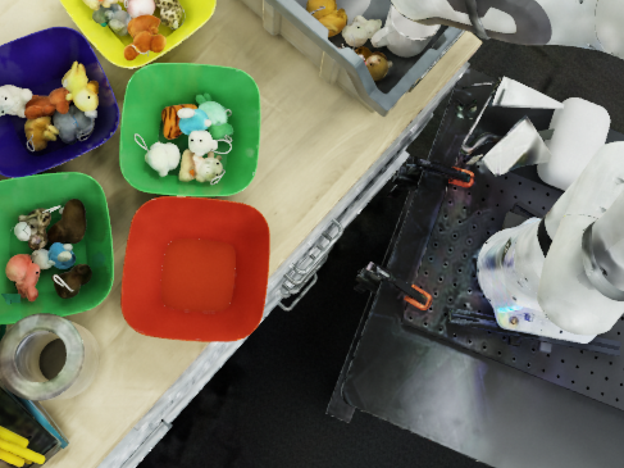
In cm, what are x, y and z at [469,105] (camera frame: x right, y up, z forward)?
(27.3, 22.1, 153.4)

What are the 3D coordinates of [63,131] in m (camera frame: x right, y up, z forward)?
(-0.360, 0.150, 1.312)

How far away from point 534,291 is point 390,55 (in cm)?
42.8

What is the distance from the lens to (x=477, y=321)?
4.747ft

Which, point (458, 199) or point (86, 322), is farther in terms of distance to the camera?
point (458, 199)

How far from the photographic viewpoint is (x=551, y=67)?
2396 mm

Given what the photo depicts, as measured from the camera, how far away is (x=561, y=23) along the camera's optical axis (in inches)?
34.74

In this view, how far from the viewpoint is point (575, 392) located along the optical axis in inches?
57.95

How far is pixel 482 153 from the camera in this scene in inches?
60.23

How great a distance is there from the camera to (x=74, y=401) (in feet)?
4.24

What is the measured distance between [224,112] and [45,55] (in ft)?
0.91

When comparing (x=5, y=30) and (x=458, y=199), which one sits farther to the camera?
(x=458, y=199)

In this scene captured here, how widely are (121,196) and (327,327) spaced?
97.7 cm

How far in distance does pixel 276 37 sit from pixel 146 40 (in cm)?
20.8

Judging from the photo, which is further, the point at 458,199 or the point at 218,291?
the point at 458,199

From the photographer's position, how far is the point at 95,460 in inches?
50.53

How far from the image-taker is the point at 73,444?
4.213 ft
